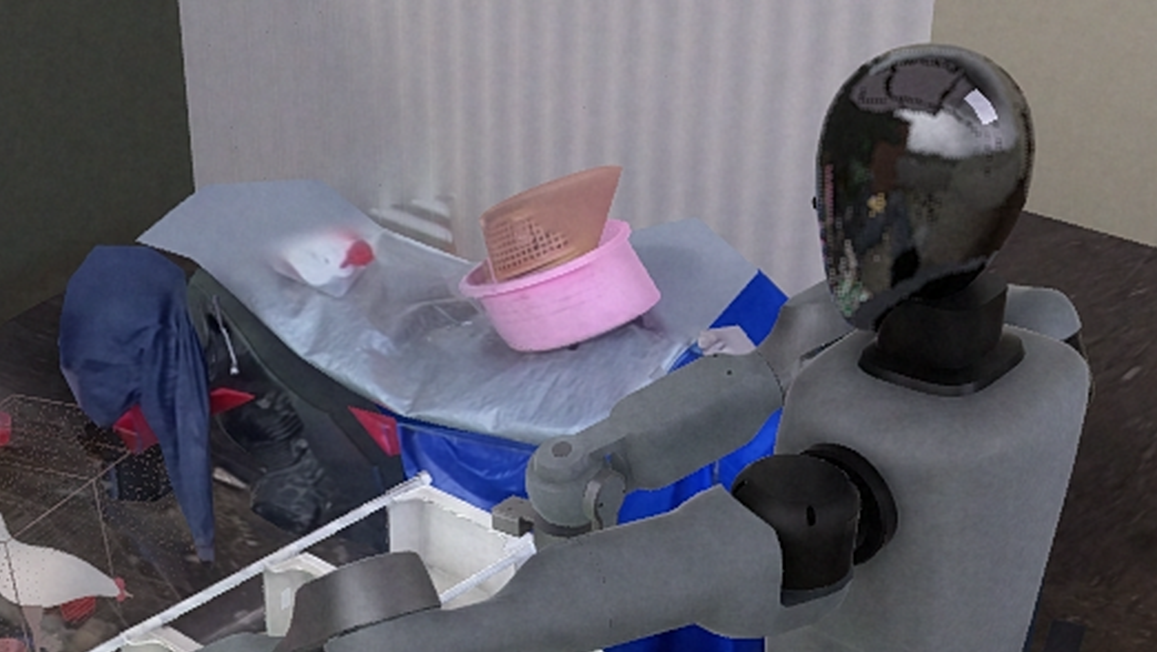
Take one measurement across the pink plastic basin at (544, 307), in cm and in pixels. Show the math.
Actual size ≈ 24.9 cm
Opposite edges: (486, 314), (642, 265)
Size in the image = √((642 - 486)² + (314 - 265)²) = 164 px
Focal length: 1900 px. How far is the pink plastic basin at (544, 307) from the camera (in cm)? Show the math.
Distance = focal length × actual size / size in the image = 1900 × 24.9 / 164 = 288.5 cm
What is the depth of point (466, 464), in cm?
303.8
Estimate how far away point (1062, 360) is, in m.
1.588
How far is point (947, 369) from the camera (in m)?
1.543
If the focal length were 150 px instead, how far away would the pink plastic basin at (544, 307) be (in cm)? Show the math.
Distance = focal length × actual size / size in the image = 150 × 24.9 / 164 = 22.8 cm
